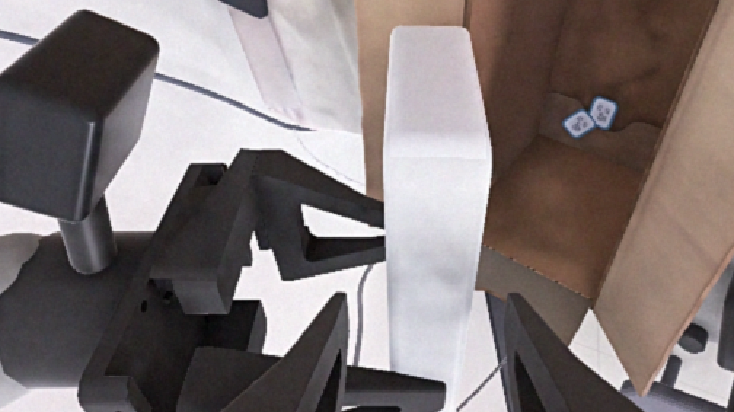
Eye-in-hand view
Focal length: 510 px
Q1. With 4 cm more along my pointing direction, would I still be short of the point at (685, 203)? Reply YES or NO.
A1. YES

Q2. What would it take, sideways and vertically, for the arm to point at the point at (720, 72), in centimetres? A rough figure will do.
A2. Aiming the tool tip at the point at (720, 72) without moving forward requires 10 cm right and 4 cm up.

Q3. What distance along the pointing axis separates the jaws from the point at (720, 72), in centimetres? A rough figure will do.
A3. The approach depth from the fingertips to the point at (720, 72) is about 7 cm.

